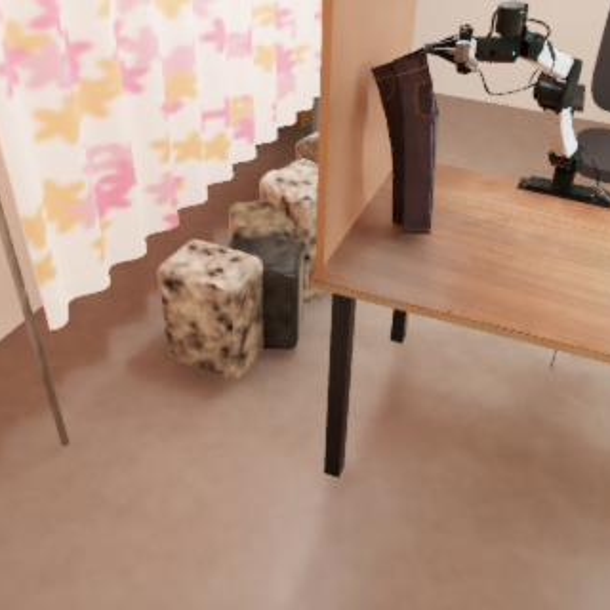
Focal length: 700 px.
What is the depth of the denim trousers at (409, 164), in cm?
183.4
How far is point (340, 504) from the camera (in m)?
2.11
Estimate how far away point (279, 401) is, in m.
2.44
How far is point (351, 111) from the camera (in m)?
1.71
